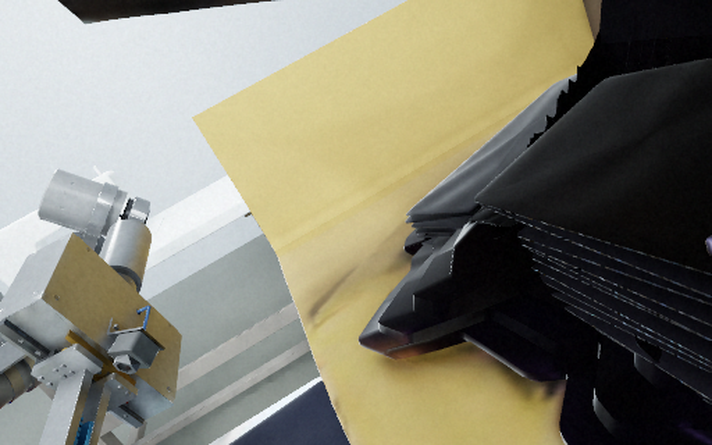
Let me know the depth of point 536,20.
75.7 centimeters
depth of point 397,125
74.6 centimeters
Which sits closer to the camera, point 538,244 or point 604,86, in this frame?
point 538,244
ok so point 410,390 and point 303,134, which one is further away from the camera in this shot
point 303,134
